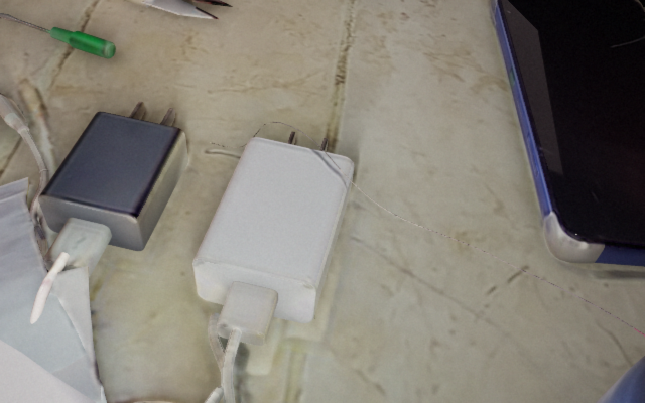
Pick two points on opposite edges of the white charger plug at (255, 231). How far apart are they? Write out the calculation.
Physical size ≈ 4.0 cm
Opposite edges: (212, 219), (332, 254)
Apparent size = √((332 − 212)² + (254 − 219)²) = 125 px
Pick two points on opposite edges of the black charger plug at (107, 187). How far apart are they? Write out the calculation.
Physical size ≈ 3.8 cm
Opposite edges: (61, 164), (161, 214)
Apparent size = √((161 − 61)² + (214 − 164)²) = 112 px
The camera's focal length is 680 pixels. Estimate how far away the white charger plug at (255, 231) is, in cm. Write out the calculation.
Distance from the camera = focal length × physical size ÷ apparent size = 680 × 4.0 ÷ 125 = 21.8 cm
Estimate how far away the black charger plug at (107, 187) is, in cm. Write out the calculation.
Distance from the camera = focal length × physical size ÷ apparent size = 680 × 3.8 ÷ 112 = 23.1 cm
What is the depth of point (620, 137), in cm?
27.2
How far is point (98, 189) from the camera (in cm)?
22.6
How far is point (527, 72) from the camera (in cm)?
29.6
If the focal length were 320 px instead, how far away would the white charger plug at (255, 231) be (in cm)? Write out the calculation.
Distance from the camera = focal length × physical size ÷ apparent size = 320 × 4.0 ÷ 125 = 10.2 cm
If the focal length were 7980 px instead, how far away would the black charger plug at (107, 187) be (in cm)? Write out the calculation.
Distance from the camera = focal length × physical size ÷ apparent size = 7980 × 3.8 ÷ 112 = 270.8 cm
